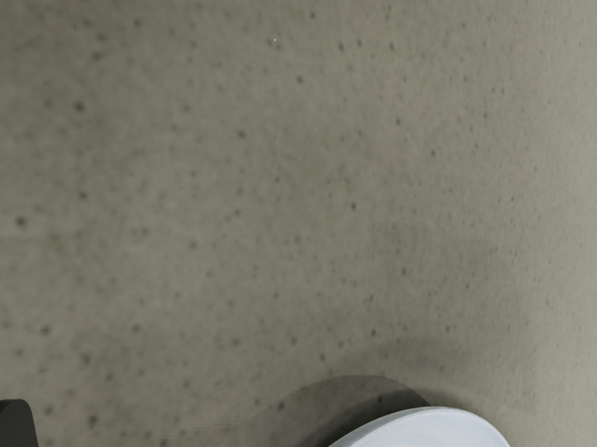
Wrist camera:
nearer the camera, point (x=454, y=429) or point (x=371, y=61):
point (x=371, y=61)
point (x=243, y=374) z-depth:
19.7 centimeters
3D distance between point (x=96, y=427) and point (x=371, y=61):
18.3 centimeters
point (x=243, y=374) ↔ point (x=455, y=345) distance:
13.7 centimeters
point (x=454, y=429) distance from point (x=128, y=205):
20.6 centimeters
